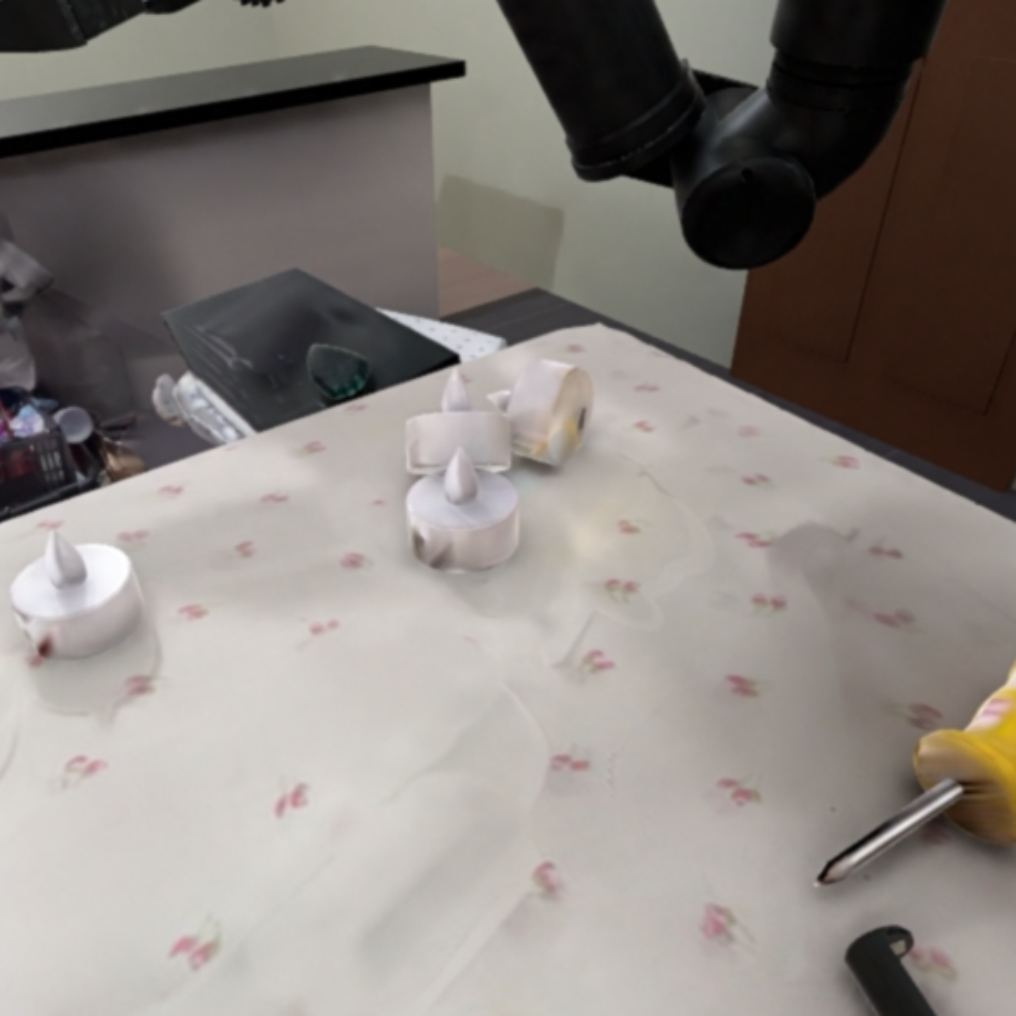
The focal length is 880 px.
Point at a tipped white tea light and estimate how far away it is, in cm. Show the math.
Location: (559, 424)
Opposite edges: (487, 398), (590, 420)
Apparent size = sqrt((590 - 487)**2 + (420 - 398)**2) = 105 px
True size ~ 4.0 cm
Depth = focal length * true size / apparent size = 880 * 4.0 / 105 = 33.5 cm
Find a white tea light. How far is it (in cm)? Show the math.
Location: (90, 613)
Opposite edges: (38, 655), (115, 549)
Apparent size = sqrt((115 - 38)**2 + (655 - 549)**2) = 131 px
True size ~ 4.0 cm
Depth = focal length * true size / apparent size = 880 * 4.0 / 131 = 26.9 cm
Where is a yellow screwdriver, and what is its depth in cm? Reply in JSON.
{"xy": [1000, 790], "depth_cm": 18.2}
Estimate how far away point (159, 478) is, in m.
0.349
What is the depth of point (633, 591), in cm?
27.1
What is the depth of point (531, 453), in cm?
32.5
